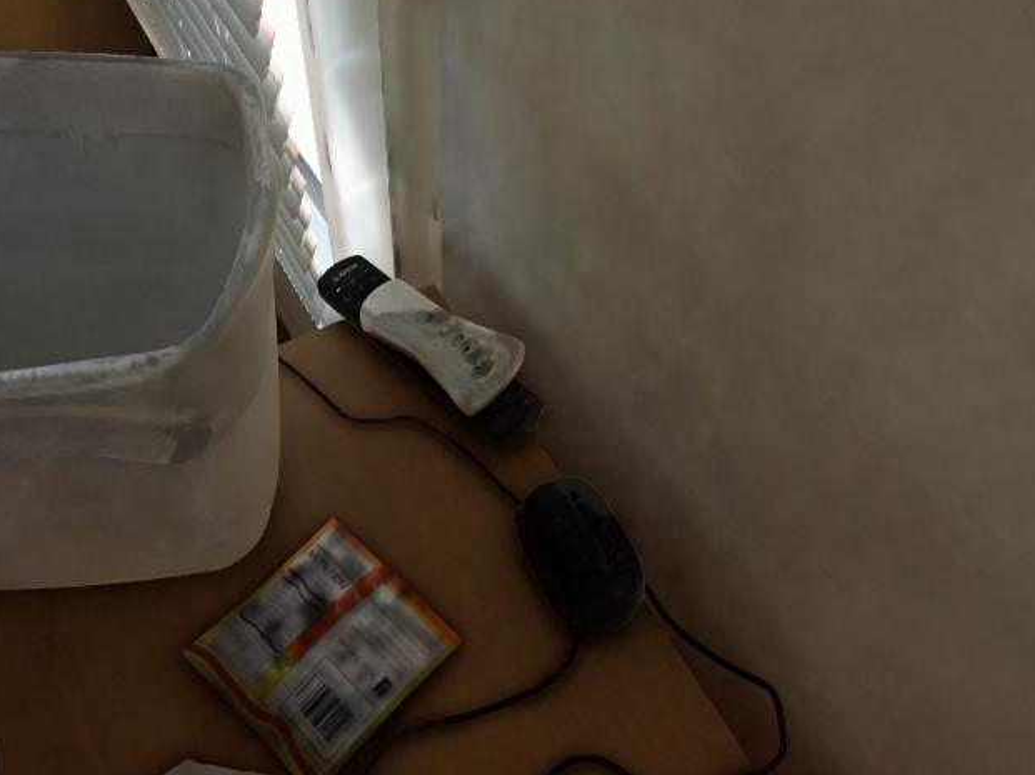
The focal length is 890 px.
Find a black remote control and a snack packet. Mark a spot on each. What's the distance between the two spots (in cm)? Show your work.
Black remote control: at (357, 274), depth ≈ 73.1 cm
Snack packet: at (289, 662), depth ≈ 54.7 cm
Gap in the image plane ≈ 24.3 cm
Depth gap = 73.1 - 54.7 = 18.4 cm
Straight-line distance = √(gap in the image plane² + depth gap²) = √(24.3² + 18.4²) = 30.5 cm
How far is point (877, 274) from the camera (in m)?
0.373
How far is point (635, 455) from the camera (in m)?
0.646
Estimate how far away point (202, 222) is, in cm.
53.2
